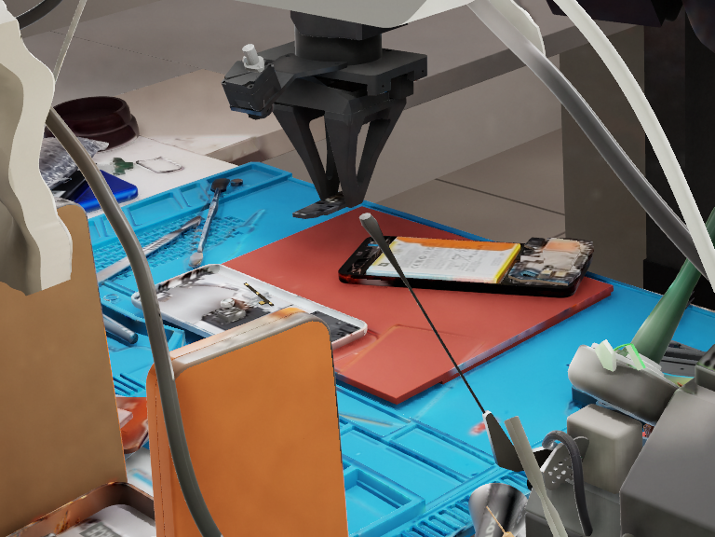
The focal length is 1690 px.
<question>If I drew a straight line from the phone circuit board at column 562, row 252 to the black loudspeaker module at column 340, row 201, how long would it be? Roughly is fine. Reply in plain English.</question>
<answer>The vector from the phone circuit board at column 562, row 252 to the black loudspeaker module at column 340, row 201 has a length of 15 centimeters.</answer>
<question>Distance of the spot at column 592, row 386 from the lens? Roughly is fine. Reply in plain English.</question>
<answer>From the viewpoint of this photo, the spot at column 592, row 386 is 79 centimeters away.</answer>
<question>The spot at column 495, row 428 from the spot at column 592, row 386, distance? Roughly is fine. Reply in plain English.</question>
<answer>The estimated distance from the spot at column 592, row 386 to the spot at column 495, row 428 is 6 centimeters.</answer>
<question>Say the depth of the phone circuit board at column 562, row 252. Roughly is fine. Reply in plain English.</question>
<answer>As far as I can tell, the phone circuit board at column 562, row 252 is 113 centimeters from the camera.</answer>
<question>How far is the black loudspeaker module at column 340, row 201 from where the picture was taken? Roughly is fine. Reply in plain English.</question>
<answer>The range from the camera to the black loudspeaker module at column 340, row 201 is 114 centimeters.</answer>
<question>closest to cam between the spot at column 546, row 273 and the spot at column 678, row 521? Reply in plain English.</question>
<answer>Between the spot at column 546, row 273 and the spot at column 678, row 521, the one that comes first in depth is the spot at column 678, row 521.</answer>
